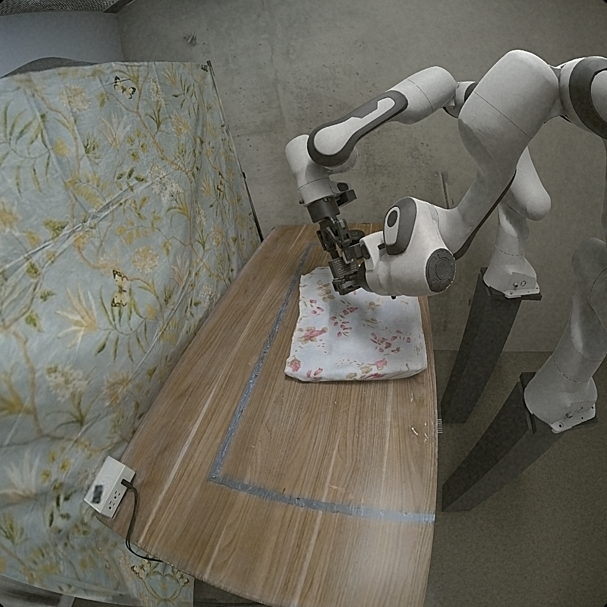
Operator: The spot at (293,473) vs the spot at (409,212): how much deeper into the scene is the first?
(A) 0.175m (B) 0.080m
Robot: B
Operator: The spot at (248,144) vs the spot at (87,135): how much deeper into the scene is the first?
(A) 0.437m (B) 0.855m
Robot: B
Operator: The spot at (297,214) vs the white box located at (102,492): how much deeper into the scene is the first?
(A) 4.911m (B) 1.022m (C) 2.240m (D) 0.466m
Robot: B
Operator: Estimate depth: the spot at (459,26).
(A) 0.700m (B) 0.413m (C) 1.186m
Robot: A
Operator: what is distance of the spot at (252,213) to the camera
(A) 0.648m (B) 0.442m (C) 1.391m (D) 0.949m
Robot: C
